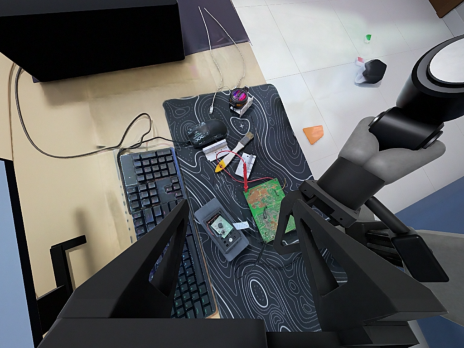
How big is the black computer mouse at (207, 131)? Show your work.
Actual size ≈ 12.0 cm
Edge pixels: (189, 139), (225, 124)
Apparent size = √((225 - 189)² + (139 - 124)²) = 39 px
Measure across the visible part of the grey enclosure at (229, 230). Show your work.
Actual size ≈ 15.1 cm
Edge pixels: (208, 201), (243, 249)
Apparent size = √((243 - 208)² + (249 - 201)²) = 59 px
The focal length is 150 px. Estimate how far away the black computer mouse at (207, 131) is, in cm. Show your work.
Distance = focal length × actual size / apparent size = 150 × 12.0 / 39 = 46.2 cm
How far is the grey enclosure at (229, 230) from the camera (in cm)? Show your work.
Distance = focal length × actual size / apparent size = 150 × 15.1 / 59 = 38.4 cm
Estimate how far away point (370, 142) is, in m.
0.180
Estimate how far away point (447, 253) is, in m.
0.306
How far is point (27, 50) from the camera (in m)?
0.346
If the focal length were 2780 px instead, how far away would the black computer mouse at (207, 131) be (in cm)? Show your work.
Distance = focal length × actual size / apparent size = 2780 × 12.0 / 39 = 855.4 cm
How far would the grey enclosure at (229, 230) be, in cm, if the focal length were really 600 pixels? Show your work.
Distance = focal length × actual size / apparent size = 600 × 15.1 / 59 = 153.6 cm
